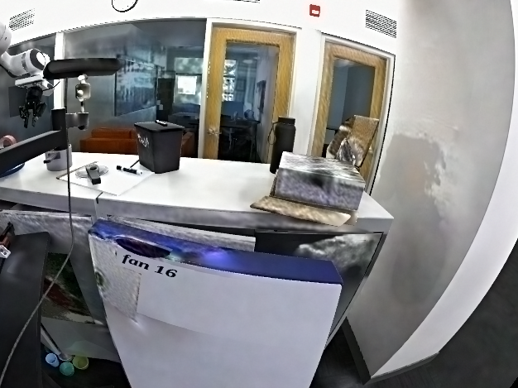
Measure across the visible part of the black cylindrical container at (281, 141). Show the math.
Actual span ≈ 9.7 cm
Edge pixels: (269, 143), (293, 147)
Span in pixels = √((293 − 269)² + (147 − 143)²) = 24 px
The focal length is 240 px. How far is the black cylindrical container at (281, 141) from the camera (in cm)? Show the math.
Depth = focal length × actual span / span in pixels = 240 × 9.7 / 24 = 97.0 cm
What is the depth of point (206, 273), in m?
0.488
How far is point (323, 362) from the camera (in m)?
1.079
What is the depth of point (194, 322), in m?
0.513
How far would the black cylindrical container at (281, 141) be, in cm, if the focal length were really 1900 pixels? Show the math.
Depth = focal length × actual span / span in pixels = 1900 × 9.7 / 24 = 767.9 cm
